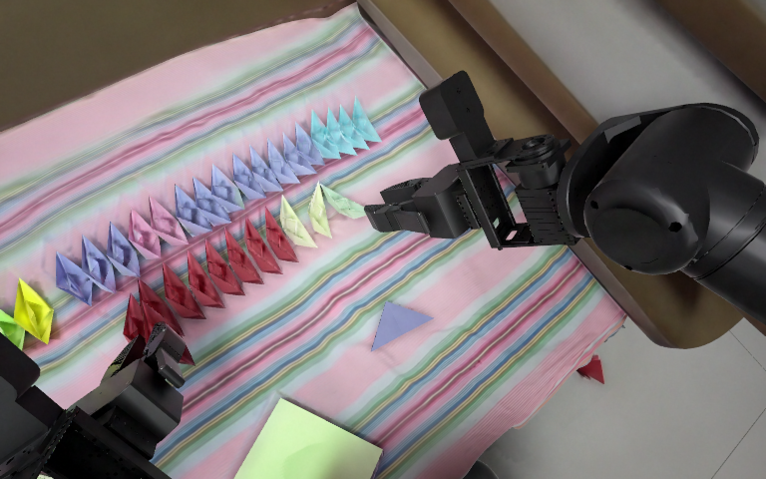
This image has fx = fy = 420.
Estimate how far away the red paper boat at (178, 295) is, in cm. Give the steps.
True span ≈ 7.2 cm
Opposite edges: (162, 271), (194, 319)
Span in the image = √((194 - 162)² + (319 - 271)²) = 58 px
Depth = focal length × true span / span in the image = 420 × 7.2 / 58 = 52.1 cm
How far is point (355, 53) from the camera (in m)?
0.710
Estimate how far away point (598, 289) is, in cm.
63.5
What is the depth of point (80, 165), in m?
0.572
